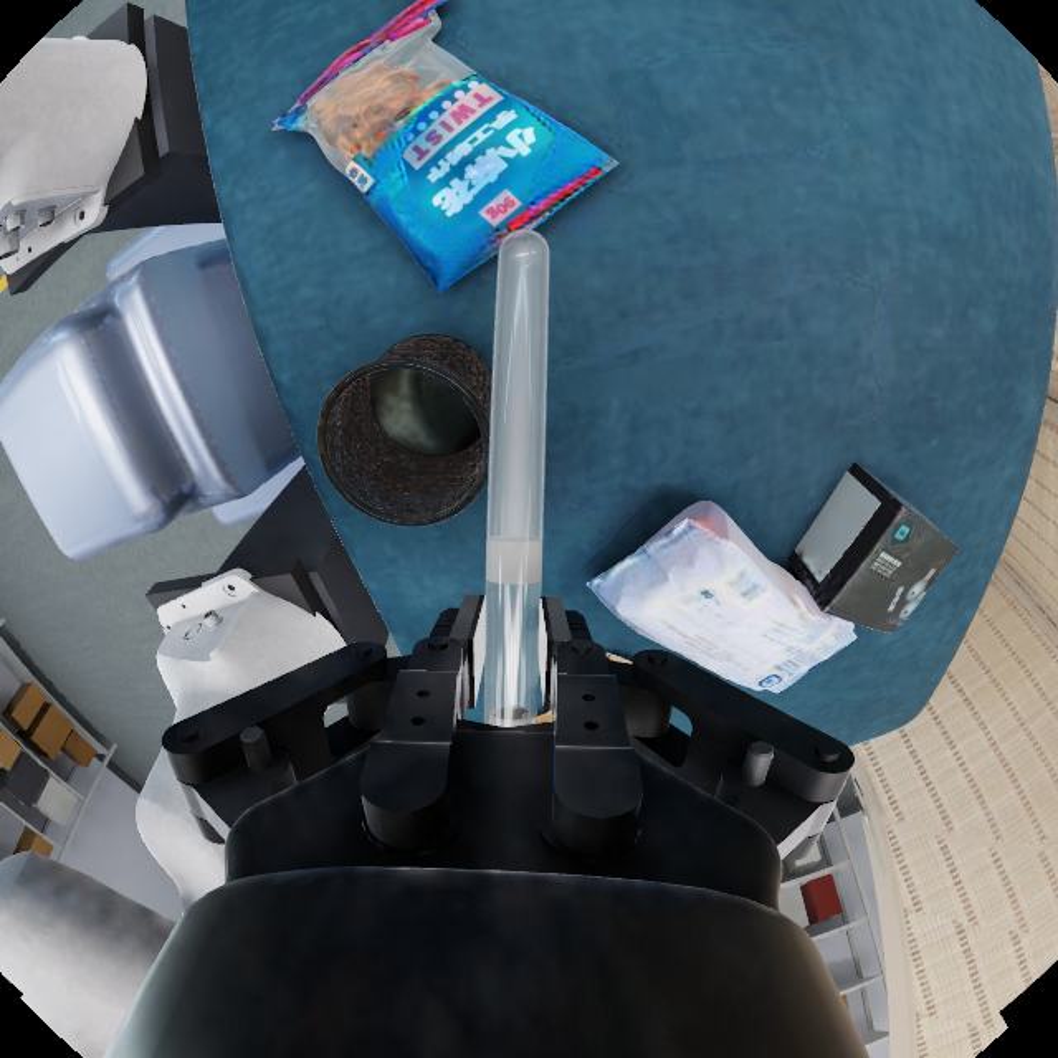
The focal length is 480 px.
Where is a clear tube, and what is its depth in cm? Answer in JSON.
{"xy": [511, 670], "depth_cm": 14.8}
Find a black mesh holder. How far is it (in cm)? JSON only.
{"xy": [438, 409], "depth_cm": 29.8}
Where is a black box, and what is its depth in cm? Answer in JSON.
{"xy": [863, 556], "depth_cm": 28.6}
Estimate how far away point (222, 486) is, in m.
0.38
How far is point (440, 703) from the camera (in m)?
0.08
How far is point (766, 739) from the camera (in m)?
0.07
